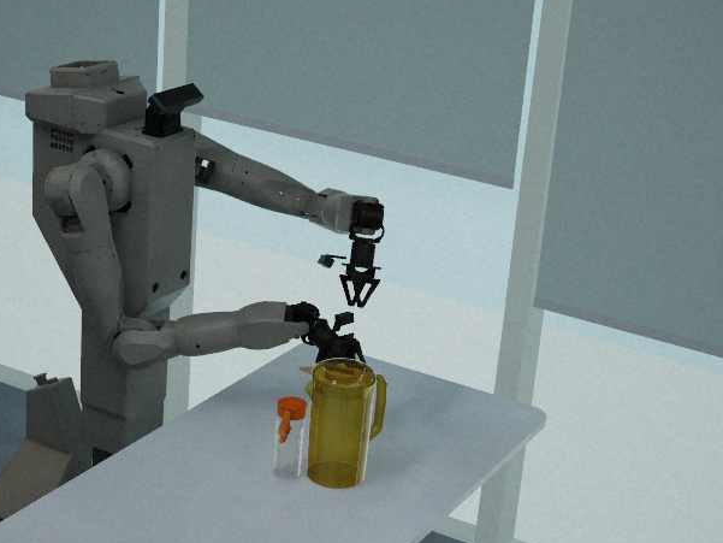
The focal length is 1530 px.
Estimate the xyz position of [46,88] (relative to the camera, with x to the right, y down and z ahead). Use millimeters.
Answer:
(-793, -460, 3850)

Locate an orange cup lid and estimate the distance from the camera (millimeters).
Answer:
(288,412), 3522 millimeters

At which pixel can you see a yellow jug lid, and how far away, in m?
(339,370), 3.524 m

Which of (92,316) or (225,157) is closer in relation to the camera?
(92,316)

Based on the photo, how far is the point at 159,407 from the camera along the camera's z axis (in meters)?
4.13

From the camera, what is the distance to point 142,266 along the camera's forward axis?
382.5 cm

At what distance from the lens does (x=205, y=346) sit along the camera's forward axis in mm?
3784

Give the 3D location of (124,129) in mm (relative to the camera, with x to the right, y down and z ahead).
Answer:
(-587, -352, 3791)

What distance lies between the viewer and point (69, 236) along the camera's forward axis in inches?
145.61

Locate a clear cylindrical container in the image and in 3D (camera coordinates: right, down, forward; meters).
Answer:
[286,452], at (-0.174, 0.420, 3.559)

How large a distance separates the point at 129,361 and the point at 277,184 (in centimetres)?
63.3

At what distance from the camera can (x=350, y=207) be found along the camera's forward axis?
3.70m

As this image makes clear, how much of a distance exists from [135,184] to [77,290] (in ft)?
1.22

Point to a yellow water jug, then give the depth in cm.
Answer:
[332,432], 351.1 cm

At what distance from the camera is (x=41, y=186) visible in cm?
392.4

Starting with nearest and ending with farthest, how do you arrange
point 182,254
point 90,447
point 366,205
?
point 366,205, point 182,254, point 90,447

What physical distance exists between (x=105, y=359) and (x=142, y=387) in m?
0.13

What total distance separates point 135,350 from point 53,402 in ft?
1.67

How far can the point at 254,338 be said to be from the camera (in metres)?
3.78

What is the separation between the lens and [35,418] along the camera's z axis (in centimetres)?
423.4

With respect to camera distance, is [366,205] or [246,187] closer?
[366,205]
